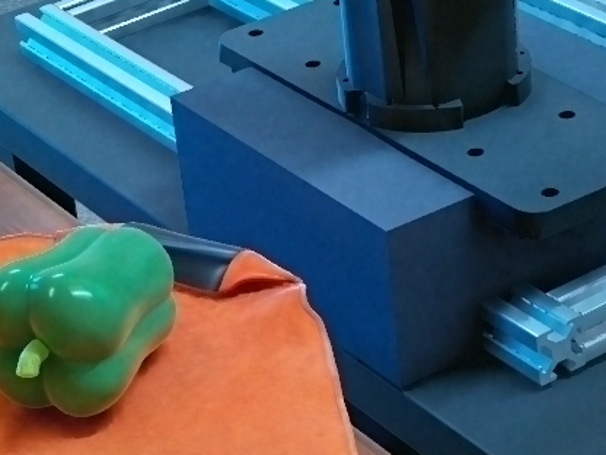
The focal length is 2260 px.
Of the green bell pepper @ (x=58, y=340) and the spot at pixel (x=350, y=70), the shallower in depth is the green bell pepper @ (x=58, y=340).
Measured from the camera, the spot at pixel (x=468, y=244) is 757 mm away.
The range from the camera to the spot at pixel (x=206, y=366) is 659 mm.
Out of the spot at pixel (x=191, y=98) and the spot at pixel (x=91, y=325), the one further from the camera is the spot at pixel (x=191, y=98).
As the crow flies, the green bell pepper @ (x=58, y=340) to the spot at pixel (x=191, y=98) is 232 mm.
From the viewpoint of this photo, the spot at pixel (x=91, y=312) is 618 mm away.
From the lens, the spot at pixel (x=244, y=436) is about 628 mm away.
